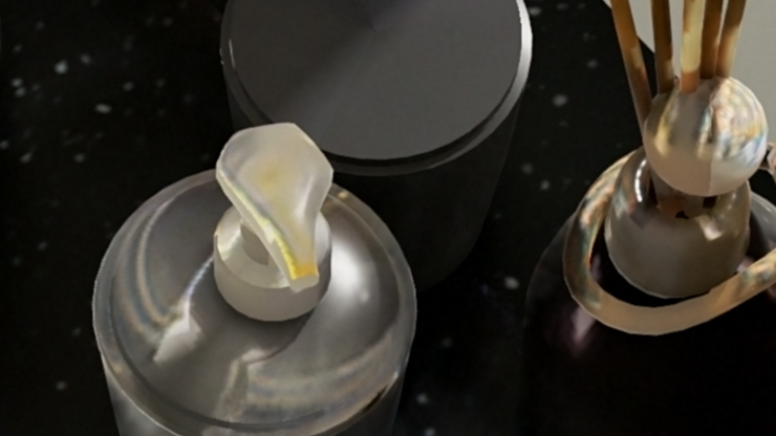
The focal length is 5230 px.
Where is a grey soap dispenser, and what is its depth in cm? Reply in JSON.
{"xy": [256, 398], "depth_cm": 127.5}
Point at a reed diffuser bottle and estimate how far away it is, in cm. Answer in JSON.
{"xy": [698, 280], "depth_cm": 127.2}
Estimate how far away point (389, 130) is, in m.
1.350
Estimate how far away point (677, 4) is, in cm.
141.7
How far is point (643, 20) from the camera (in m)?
1.456
